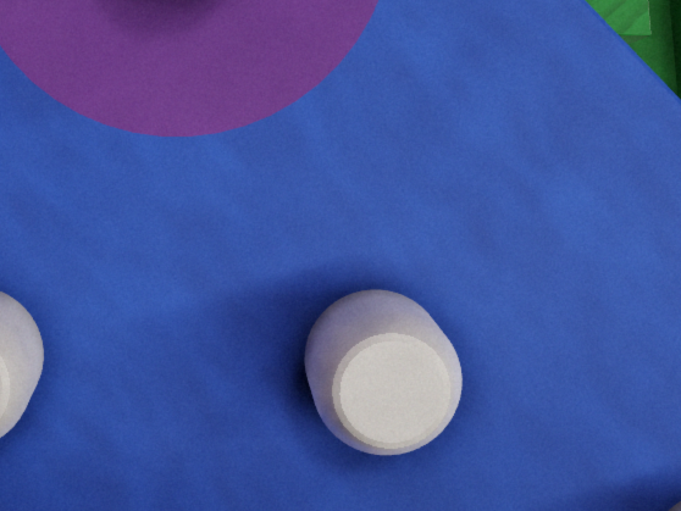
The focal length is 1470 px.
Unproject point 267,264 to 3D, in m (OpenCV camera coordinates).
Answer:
(-0.005, 0.001, 0.096)

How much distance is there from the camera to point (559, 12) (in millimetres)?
96

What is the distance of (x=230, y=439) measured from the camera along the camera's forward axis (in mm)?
98

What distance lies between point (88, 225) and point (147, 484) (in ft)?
0.059

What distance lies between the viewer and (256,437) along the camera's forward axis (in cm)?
9.8

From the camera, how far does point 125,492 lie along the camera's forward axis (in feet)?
0.321

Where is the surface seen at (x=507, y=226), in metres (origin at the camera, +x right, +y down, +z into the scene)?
(0.011, -0.002, 0.097)

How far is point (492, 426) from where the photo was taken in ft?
0.326

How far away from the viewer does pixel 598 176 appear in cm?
9.7

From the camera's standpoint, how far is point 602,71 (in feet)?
0.316

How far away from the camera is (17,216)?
9.4 centimetres

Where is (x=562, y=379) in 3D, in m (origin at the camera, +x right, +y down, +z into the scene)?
(0.014, 0.008, 0.099)

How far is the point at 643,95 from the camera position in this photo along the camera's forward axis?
9.7cm
